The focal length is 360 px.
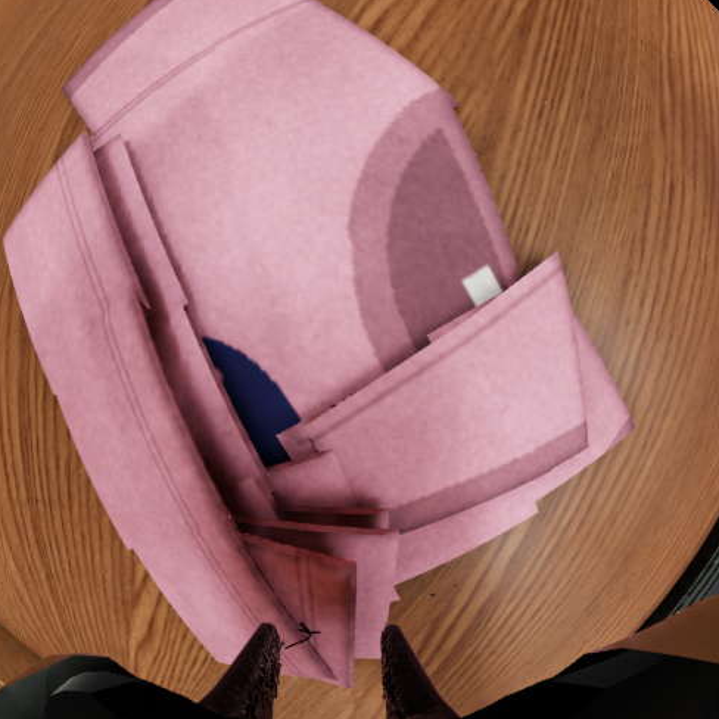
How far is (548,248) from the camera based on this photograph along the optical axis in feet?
0.432

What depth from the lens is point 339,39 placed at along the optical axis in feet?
0.362

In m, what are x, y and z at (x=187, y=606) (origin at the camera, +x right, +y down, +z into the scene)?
(-0.074, 0.107, 0.119)

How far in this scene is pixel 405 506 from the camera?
0.431 feet

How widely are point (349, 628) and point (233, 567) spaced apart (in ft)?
0.148

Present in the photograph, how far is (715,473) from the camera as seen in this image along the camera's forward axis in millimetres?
156

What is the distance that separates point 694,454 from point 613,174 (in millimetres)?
170

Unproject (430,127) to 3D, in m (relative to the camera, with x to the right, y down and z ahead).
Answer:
(0.028, -0.089, 0.118)

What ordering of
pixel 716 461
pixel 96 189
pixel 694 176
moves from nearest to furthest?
pixel 96 189 → pixel 694 176 → pixel 716 461

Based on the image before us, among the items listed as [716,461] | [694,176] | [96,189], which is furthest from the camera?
[716,461]

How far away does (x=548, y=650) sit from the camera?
0.562 feet

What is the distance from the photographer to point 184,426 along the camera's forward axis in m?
0.101

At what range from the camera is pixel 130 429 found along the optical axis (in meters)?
0.106

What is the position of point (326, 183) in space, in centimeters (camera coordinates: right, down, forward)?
(-1.1, -6.4, 12.1)

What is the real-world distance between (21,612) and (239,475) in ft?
1.019

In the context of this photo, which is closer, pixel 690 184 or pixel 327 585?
pixel 327 585

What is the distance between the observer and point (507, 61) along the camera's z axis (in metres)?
0.118

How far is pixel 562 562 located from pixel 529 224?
0.172m

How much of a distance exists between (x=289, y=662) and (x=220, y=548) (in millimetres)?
63

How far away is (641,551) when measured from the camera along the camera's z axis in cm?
16.1

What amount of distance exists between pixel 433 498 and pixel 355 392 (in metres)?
0.051

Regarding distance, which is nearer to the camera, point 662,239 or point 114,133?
point 114,133

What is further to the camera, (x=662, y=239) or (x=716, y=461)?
(x=716, y=461)
